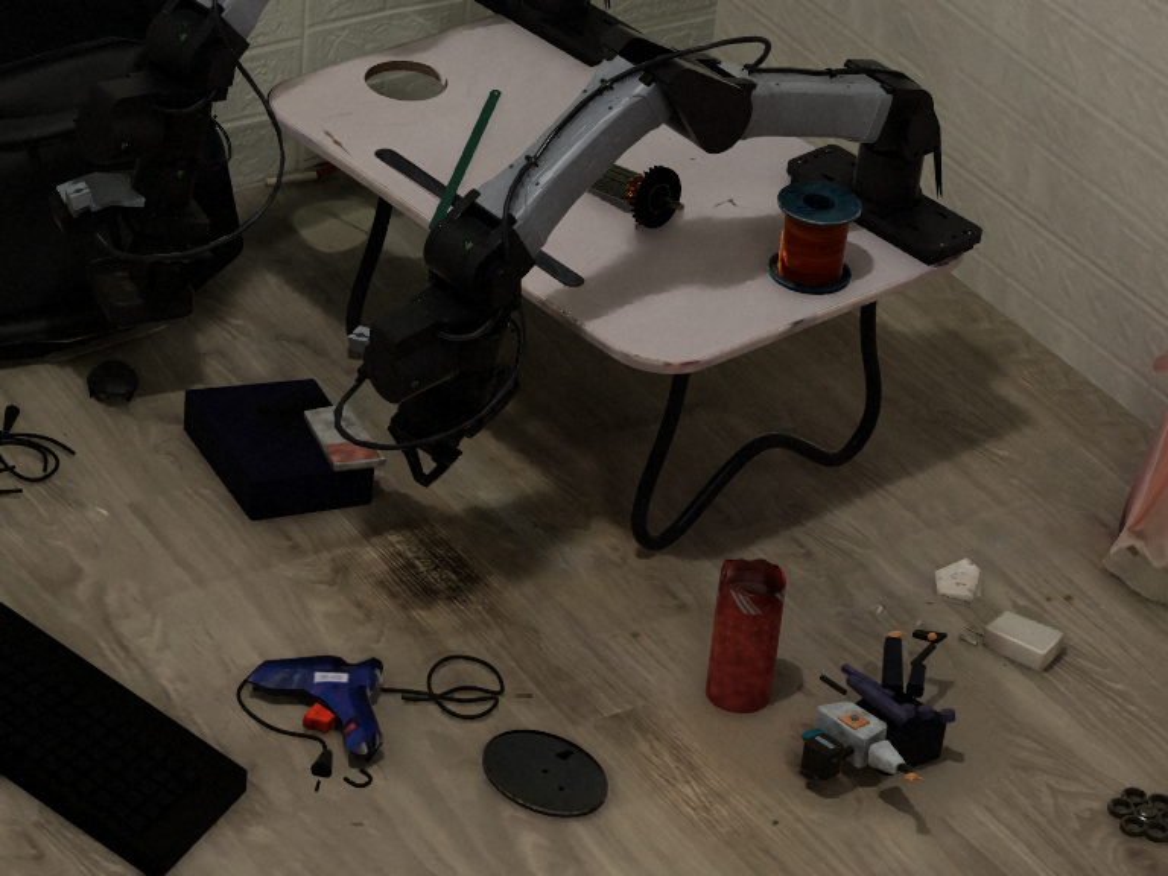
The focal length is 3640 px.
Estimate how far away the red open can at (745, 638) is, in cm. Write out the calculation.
Real size ~ 13.7 cm
Endpoints: (736, 713), (755, 560)
Size in the image = sqrt((755 - 736)**2 + (713 - 560)**2) = 154 px
Depth = focal length * real size / size in the image = 3640 * 13.7 / 154 = 323.8 cm
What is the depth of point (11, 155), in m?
3.519
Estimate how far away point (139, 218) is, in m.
3.381
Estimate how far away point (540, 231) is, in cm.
308.6
